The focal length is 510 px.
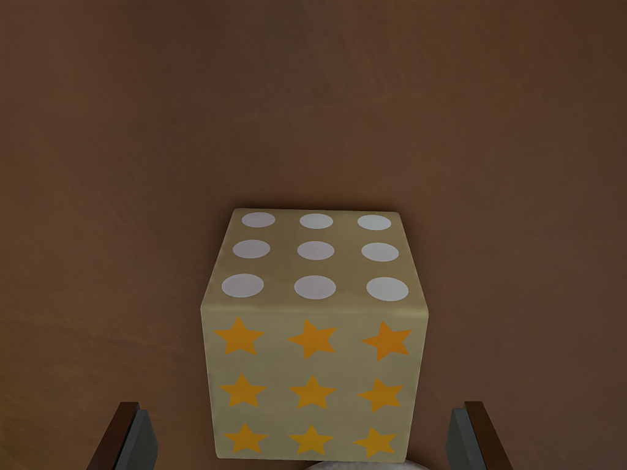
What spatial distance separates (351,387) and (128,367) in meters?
0.107

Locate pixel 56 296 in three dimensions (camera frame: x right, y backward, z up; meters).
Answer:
(-0.091, -0.180, -0.022)

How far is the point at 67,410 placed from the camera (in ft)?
0.683

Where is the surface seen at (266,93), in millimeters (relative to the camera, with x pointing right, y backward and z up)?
(-13, -145, 40)

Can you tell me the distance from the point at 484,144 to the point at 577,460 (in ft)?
0.504

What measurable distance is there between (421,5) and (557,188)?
0.230 ft

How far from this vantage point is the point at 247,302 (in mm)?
117

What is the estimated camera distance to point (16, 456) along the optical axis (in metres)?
0.222

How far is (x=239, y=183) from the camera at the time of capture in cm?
15.9

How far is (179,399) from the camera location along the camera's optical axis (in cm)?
20.4

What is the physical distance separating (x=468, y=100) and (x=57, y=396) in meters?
0.189

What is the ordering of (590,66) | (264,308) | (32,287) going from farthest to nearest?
1. (32,287)
2. (590,66)
3. (264,308)

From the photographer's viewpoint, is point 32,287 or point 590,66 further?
point 32,287

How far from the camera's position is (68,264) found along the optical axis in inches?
6.84

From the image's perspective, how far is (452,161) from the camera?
0.154m

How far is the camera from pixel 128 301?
0.181m

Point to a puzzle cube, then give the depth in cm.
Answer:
[310, 319], 11.7 cm

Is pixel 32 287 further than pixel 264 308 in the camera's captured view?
Yes
